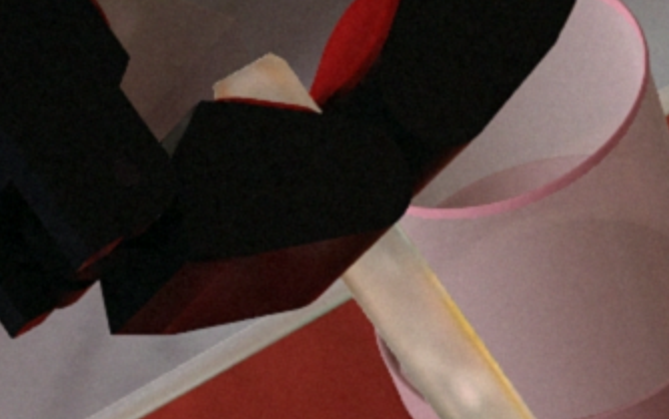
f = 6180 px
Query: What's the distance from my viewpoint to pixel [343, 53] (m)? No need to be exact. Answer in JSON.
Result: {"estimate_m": 1.3}
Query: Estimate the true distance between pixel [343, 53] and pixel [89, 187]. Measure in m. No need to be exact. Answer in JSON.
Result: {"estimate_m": 0.1}
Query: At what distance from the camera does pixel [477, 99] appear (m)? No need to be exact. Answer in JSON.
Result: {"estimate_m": 1.3}
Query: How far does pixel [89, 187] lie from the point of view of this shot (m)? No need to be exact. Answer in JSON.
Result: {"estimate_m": 1.2}
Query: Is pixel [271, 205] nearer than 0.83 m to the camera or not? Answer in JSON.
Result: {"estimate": false}
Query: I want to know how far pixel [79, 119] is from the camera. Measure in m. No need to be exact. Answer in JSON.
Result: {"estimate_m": 1.2}
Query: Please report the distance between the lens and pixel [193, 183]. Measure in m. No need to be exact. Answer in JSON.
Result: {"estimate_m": 1.2}
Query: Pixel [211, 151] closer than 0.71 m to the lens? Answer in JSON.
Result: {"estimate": false}
